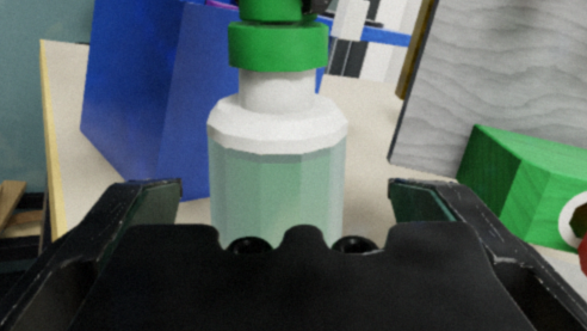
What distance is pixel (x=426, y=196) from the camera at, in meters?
It's roughly 0.096 m from the lens.
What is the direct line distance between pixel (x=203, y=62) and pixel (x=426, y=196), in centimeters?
Looks like 17.0 cm.
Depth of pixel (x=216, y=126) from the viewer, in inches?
About 4.6 in from the camera.
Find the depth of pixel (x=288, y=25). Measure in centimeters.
It's about 11.2 cm away.
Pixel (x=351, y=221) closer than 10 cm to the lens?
no
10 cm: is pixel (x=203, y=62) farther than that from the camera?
yes
